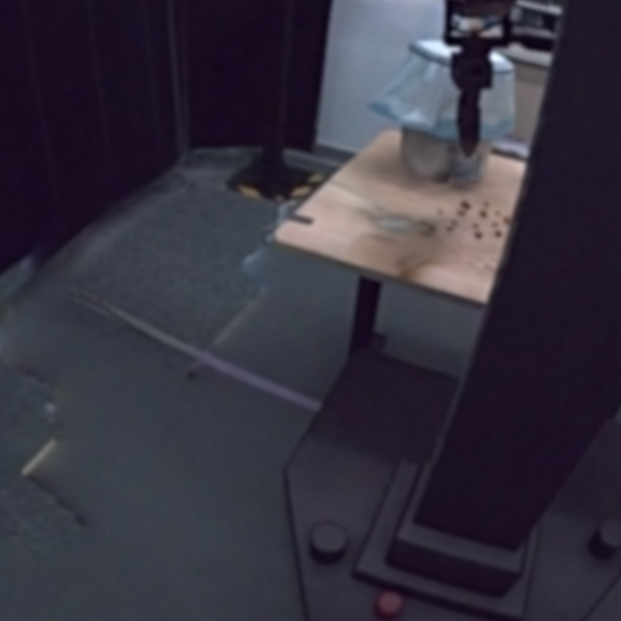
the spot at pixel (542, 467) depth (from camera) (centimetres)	50.9
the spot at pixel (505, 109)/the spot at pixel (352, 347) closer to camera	spot at pixel (505, 109)
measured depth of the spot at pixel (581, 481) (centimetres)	82.2
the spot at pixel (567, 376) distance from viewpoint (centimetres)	43.2
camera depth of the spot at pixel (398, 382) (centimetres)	100.7
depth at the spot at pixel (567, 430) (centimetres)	46.7
